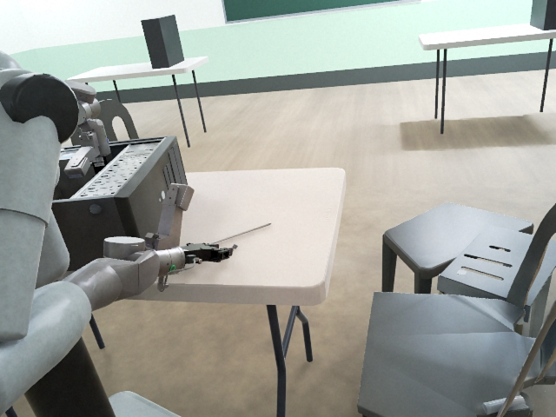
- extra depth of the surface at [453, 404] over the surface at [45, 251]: 20.3 centimeters
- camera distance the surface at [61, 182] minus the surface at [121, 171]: 17.8 centimeters
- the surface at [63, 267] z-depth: 77.1 centimeters
